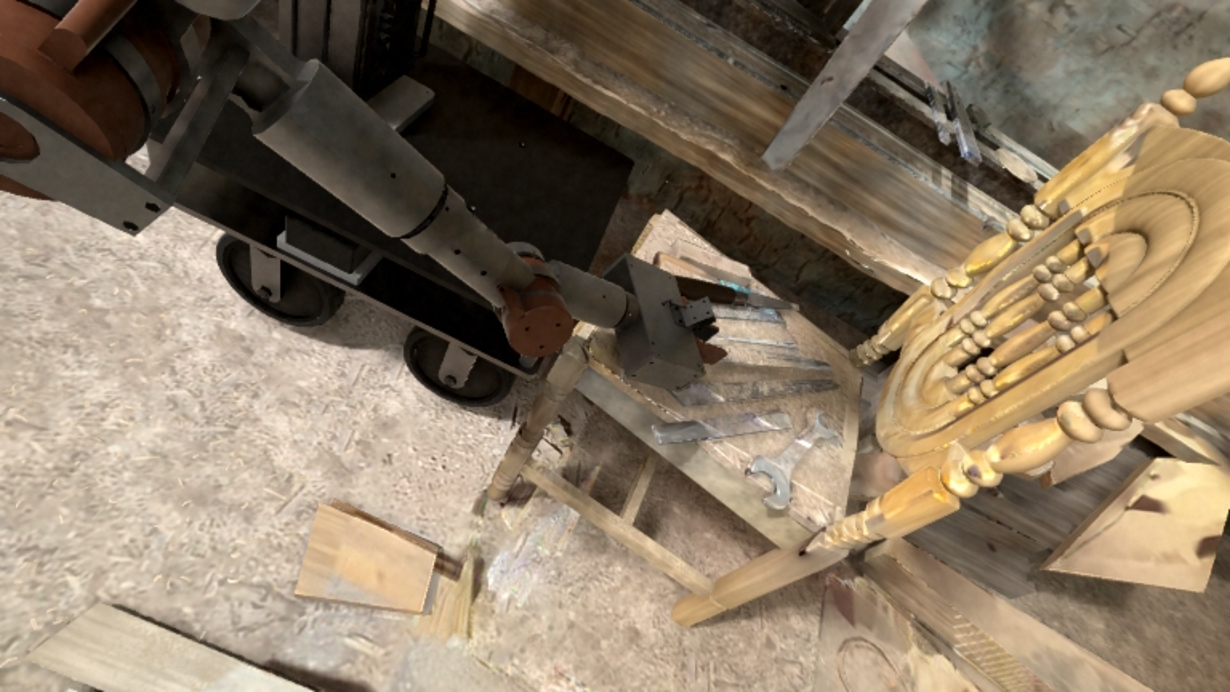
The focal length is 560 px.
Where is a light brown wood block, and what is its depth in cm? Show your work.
Location: (404, 567)
Opposite edges: (306, 549), (428, 583)
Size in the image = sqrt((428 - 306)^2 + (583 - 549)^2) = 127 px
Real size ≈ 16.9 cm
Distance from the camera = focal length * real size / size in the image = 560 * 16.9 / 127 = 74.5 cm
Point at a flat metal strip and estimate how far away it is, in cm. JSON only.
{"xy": [753, 316], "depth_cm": 84.3}
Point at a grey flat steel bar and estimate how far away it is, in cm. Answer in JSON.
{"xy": [848, 76], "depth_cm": 71.1}
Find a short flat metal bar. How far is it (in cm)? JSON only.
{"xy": [719, 423], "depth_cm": 68.3}
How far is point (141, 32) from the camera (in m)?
0.226
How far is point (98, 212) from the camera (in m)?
0.225
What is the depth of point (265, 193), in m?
0.622
